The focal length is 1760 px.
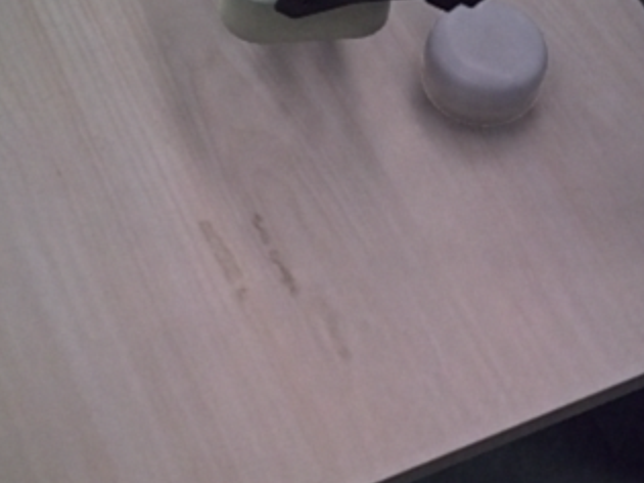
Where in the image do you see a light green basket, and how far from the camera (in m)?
[240, 19], 0.874 m

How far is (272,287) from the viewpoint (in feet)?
2.858

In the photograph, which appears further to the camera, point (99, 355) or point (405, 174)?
point (405, 174)

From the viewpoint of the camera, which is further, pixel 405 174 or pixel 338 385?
pixel 405 174

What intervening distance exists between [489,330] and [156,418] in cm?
16.9

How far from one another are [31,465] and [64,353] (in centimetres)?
6.0

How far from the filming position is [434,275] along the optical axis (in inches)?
34.67

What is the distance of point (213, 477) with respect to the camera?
2.666ft

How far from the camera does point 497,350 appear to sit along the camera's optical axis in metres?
0.859

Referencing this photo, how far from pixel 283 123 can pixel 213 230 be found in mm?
77

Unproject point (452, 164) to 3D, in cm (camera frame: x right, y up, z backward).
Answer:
(6.8, 4.0, -91.9)

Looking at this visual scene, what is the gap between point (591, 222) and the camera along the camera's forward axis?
35.61 inches

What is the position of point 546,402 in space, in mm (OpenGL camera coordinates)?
(108, -77, -845)

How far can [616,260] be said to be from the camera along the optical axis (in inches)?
35.12

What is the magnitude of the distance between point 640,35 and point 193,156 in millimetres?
262

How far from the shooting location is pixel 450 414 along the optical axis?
0.838m

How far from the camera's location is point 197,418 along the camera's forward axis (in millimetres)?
829

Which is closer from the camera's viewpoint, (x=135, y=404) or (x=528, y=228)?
(x=135, y=404)
